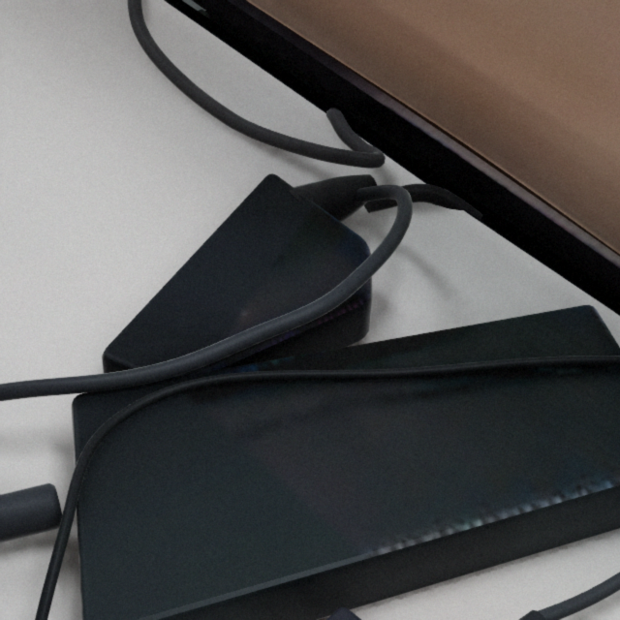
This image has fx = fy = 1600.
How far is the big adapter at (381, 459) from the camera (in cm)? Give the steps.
Actual size ≈ 8.1 cm
Endpoints: (377, 379), (388, 598)
Apparent size = √((388 − 377)² + (598 − 379)²) = 219 px
Distance from the camera = focal length × actual size / apparent size = 1600 × 8.1 / 219 = 59.2 cm
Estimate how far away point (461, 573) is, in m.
0.553
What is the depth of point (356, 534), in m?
0.529
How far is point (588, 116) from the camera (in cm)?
73.8
